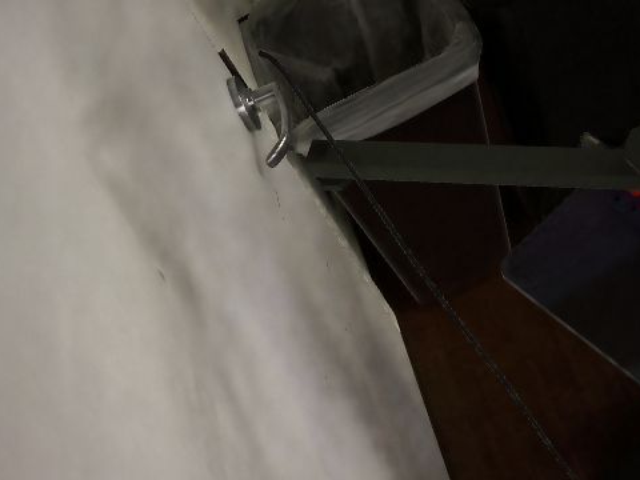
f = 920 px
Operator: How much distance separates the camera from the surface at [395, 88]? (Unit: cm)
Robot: 153.3 cm
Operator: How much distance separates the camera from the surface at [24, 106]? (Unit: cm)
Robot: 61.7 cm
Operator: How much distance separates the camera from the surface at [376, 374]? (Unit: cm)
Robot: 153.6 cm
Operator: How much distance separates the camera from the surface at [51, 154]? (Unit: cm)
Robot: 62.6 cm
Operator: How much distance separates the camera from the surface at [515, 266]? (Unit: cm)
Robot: 117.2 cm
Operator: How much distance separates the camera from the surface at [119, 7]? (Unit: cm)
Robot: 94.4 cm
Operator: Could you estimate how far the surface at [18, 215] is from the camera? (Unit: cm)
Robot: 54.3 cm
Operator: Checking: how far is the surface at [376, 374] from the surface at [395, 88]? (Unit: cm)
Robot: 47.5 cm
